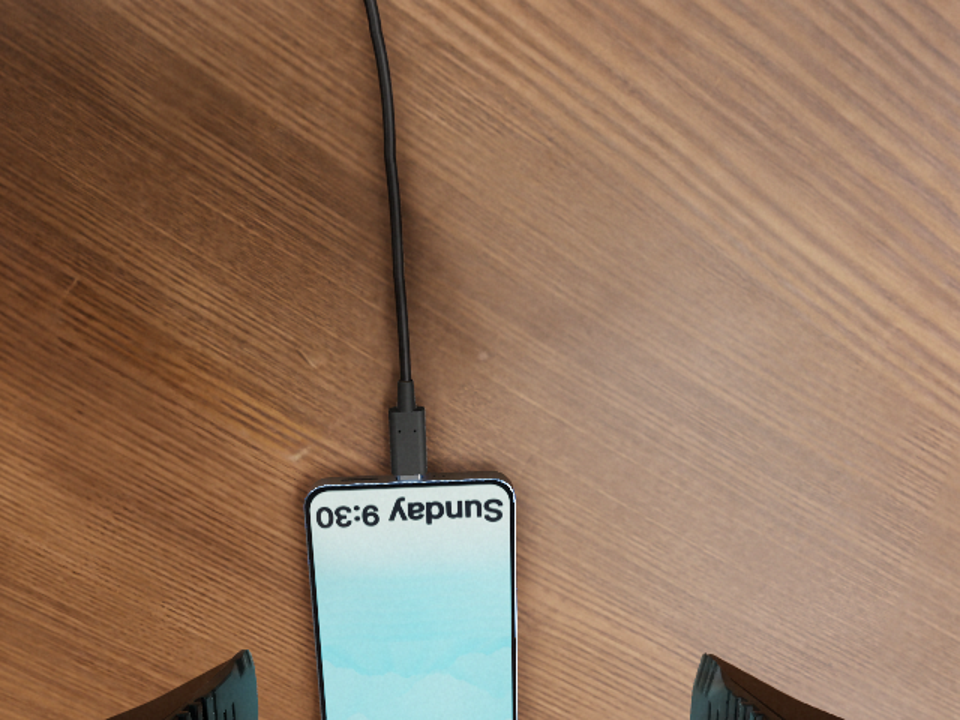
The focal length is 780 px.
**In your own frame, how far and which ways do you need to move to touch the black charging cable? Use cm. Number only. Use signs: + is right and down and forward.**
[-2.5, -10.2, 9.7]

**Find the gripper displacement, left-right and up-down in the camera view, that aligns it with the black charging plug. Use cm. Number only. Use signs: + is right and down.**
[-2.4, -1.9]

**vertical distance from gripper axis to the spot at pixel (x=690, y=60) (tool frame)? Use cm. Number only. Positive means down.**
-13.8

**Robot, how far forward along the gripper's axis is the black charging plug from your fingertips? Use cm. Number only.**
9.4

